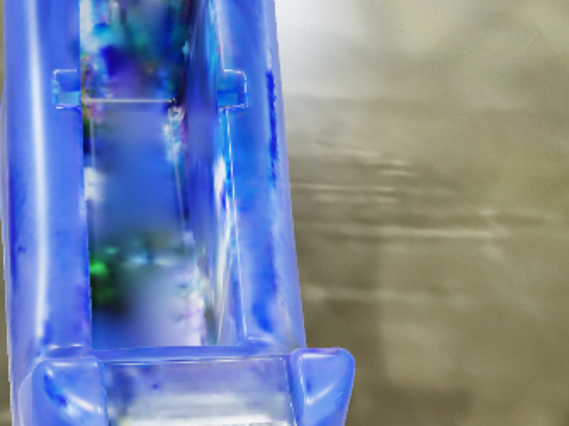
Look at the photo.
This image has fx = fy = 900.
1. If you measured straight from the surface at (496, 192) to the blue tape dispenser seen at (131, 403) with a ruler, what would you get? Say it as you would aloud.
Twenty-two centimetres
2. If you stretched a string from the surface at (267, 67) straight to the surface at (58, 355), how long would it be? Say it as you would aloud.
Nine centimetres
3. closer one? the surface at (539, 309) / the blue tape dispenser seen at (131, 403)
The blue tape dispenser seen at (131, 403)
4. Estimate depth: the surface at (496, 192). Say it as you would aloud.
Thirty-three centimetres
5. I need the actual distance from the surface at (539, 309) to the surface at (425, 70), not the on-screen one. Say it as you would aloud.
Twelve centimetres
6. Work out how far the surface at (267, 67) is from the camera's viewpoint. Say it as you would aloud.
Twenty-two centimetres
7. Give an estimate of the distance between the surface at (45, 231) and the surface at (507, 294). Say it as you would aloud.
Seventeen centimetres
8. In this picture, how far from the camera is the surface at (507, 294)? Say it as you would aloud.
Thirty centimetres
